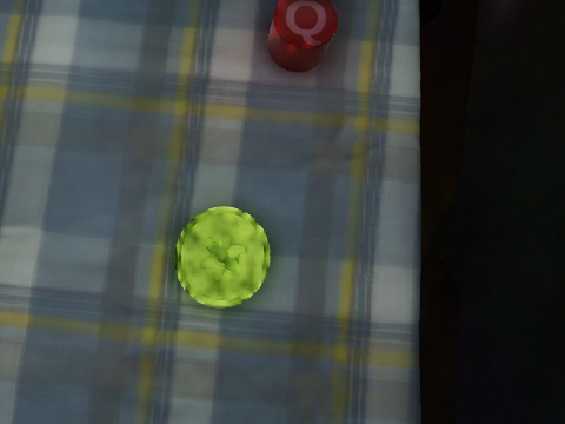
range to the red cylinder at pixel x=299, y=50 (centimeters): 29
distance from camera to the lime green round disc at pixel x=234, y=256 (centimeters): 29
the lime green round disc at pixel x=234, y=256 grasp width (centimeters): 4
